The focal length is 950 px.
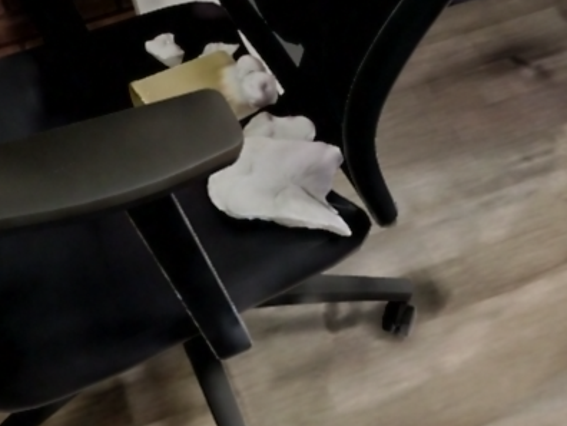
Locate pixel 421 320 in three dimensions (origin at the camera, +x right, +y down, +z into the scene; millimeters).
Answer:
(223, 174, 1528)

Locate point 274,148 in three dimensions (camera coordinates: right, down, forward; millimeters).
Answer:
(-11, -76, 1143)

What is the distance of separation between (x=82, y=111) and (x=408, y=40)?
49.4 cm

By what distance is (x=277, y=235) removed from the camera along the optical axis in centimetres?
110.3

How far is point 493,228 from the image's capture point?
1.631 m

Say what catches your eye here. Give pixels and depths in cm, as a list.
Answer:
- crumpled white tissue (254, 83): 118.3 cm

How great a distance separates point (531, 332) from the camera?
1492 mm

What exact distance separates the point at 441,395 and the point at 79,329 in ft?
2.046

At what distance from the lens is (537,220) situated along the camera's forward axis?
163.3cm

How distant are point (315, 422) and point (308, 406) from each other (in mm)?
29

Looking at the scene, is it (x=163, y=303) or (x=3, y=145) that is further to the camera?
(x=163, y=303)

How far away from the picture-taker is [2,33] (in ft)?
5.798

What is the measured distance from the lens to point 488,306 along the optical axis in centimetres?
153.2

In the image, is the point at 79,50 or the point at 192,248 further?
the point at 79,50

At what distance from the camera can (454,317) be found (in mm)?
1525

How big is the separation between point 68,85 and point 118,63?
73 mm

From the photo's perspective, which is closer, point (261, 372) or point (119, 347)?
point (119, 347)

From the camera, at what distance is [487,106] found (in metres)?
1.817
